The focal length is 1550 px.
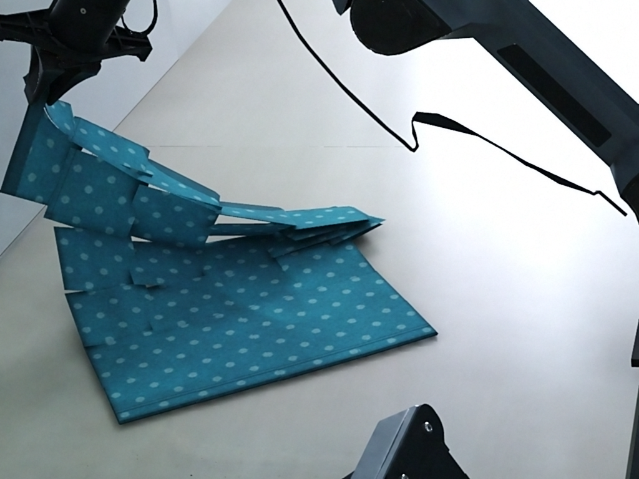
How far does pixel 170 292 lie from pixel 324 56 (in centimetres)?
68.7

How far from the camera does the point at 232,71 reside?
2.14m

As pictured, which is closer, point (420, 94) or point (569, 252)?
point (569, 252)

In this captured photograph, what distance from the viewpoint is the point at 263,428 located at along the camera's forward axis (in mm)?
1347

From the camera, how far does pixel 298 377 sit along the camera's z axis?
1415mm

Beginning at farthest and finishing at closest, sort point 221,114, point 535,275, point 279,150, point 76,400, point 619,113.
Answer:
1. point 221,114
2. point 279,150
3. point 535,275
4. point 76,400
5. point 619,113

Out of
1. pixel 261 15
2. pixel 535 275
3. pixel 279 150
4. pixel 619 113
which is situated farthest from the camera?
pixel 261 15

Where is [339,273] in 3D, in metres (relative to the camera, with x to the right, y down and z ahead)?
(0.020, 0.034, 1.569)

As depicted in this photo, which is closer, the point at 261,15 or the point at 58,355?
the point at 58,355

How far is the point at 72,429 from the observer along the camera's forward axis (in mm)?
1379

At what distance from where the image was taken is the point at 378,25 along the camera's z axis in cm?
128.0

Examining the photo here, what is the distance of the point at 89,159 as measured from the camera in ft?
5.13

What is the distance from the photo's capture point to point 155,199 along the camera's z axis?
1579 mm

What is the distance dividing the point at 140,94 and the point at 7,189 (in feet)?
1.83

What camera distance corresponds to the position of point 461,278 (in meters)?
1.54

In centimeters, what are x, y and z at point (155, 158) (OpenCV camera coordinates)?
(-20.0, -10.0, 190.3)

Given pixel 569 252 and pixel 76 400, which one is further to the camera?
pixel 569 252

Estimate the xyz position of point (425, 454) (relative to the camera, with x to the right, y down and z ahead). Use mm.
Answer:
(52, 104, 755)

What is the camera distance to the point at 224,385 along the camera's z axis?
140.6 centimetres

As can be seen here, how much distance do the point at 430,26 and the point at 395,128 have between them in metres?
0.64

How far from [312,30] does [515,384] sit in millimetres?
1007

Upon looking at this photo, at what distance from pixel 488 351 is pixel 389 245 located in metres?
0.24

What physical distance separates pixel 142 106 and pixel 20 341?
1.970ft
